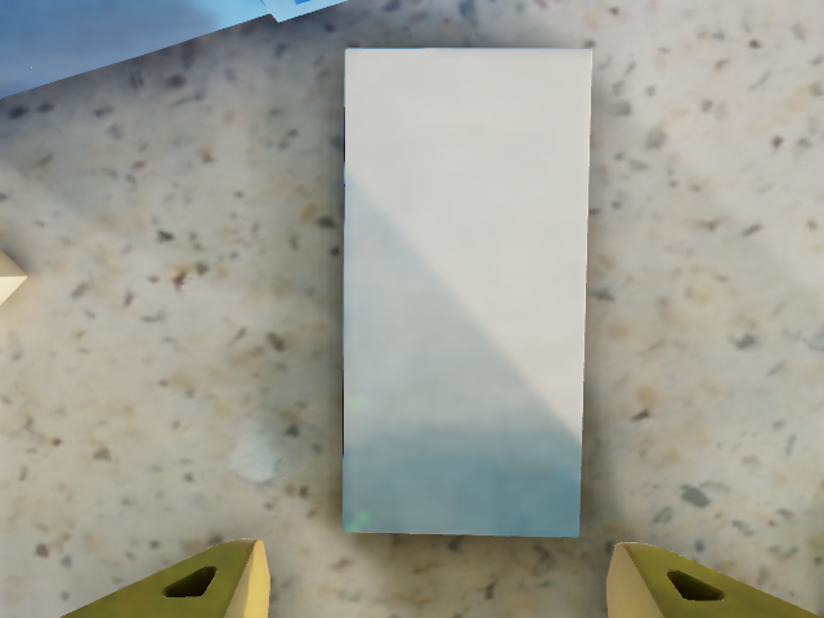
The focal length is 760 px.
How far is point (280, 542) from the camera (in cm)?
12.8
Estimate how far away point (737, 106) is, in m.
0.120
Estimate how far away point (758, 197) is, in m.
0.121
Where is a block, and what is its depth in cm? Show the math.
Position in the image: (468, 413)
Edge pixels: (458, 534), (468, 47)
Size in pixels = sqrt((468 - 458)^2 + (534 - 47)^2) = 487 px
Real size ≈ 6.4 cm
Distance = focal length * real size / size in pixels = 760 * 6.4 / 487 = 10.0 cm
